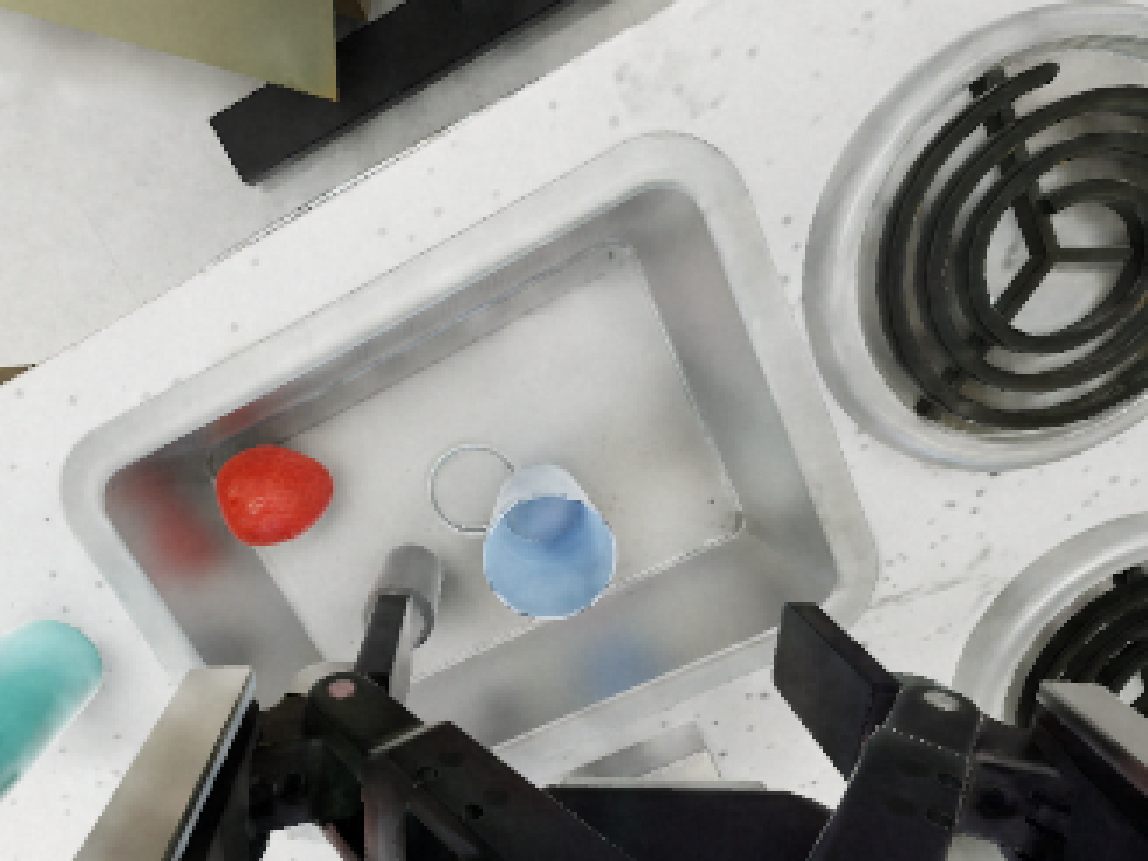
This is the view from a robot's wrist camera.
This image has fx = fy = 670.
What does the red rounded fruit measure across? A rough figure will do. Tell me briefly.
About 4 centimeters across.
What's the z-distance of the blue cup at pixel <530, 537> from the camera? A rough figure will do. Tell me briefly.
Its depth is about 31 centimeters.
